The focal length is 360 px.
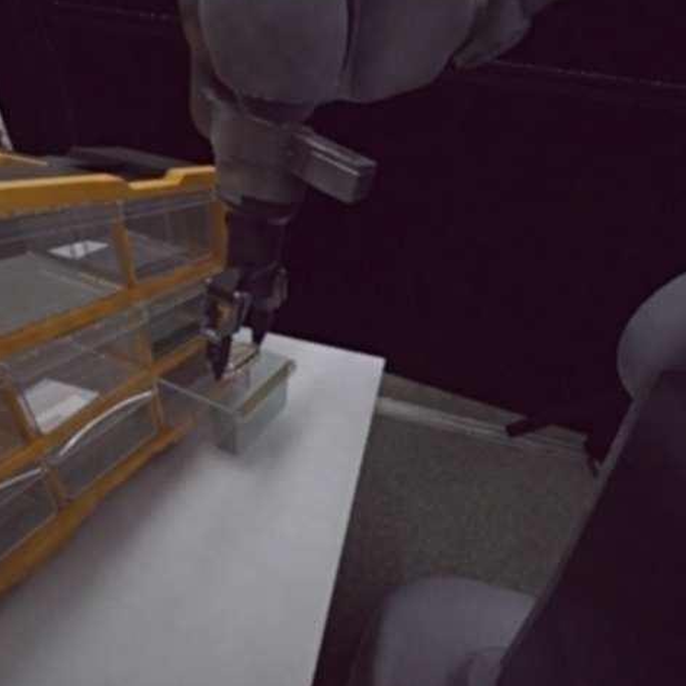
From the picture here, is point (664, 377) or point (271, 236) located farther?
point (271, 236)

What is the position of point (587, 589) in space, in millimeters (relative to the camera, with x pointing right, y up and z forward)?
(214, -217, 311)

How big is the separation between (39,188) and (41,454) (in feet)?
0.700

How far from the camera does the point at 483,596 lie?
2.249 feet

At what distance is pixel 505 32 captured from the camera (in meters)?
0.430

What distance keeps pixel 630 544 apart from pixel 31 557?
0.489 meters

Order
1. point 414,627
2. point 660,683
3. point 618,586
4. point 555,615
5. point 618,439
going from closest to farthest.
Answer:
point 660,683 → point 618,586 → point 618,439 → point 555,615 → point 414,627

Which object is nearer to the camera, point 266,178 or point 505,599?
point 266,178

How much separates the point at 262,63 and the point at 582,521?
467 mm

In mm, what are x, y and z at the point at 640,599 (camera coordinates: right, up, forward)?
(202, -176, 243)

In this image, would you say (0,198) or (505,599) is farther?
(505,599)

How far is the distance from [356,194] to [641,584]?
1.106 feet

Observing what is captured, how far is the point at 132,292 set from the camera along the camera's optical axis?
33.4cm

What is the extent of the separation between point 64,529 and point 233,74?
41.3cm

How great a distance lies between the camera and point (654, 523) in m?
0.235

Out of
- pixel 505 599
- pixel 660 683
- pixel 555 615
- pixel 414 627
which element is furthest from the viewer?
pixel 505 599

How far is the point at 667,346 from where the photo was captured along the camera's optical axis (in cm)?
24.8

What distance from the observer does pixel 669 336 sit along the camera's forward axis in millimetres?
247

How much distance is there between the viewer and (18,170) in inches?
10.46

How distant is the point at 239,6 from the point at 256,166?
0.083 meters

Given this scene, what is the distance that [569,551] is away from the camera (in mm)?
374

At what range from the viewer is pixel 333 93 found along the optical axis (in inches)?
11.60

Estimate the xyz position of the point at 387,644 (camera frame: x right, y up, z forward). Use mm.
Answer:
(75, -519, 599)
